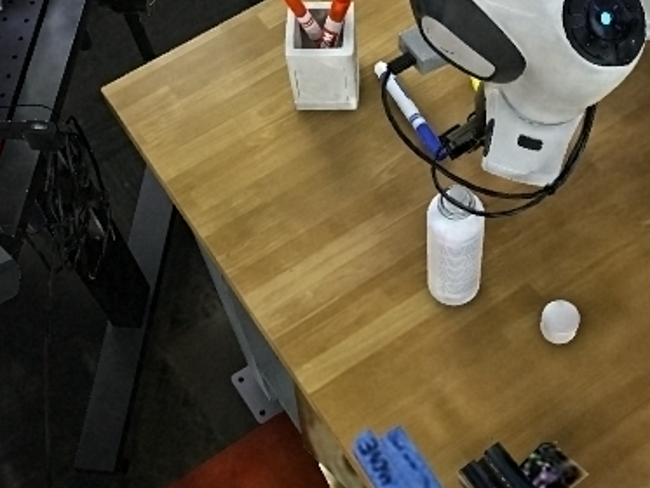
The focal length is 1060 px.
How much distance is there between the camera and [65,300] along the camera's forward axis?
191.5 cm

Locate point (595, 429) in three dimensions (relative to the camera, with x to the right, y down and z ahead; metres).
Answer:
(0.243, 0.167, 0.944)

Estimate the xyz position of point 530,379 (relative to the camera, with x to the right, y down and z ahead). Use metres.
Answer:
(0.190, 0.125, 0.972)

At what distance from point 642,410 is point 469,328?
0.571ft

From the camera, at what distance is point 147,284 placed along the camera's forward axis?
179.8cm

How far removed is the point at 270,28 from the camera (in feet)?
3.918

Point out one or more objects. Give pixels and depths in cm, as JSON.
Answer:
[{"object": "white spray can", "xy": [446, 283], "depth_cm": 97.1}]

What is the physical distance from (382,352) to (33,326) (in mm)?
1061

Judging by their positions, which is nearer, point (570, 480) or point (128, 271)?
point (570, 480)

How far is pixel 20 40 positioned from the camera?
1.181m

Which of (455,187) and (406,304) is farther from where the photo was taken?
(406,304)

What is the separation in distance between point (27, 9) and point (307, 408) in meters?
0.648

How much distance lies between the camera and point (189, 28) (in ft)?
7.168

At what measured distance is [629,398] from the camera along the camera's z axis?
3.131 feet

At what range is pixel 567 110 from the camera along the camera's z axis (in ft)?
2.766

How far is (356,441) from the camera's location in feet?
3.149

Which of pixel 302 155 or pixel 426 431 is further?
pixel 302 155

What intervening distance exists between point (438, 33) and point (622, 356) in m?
0.365
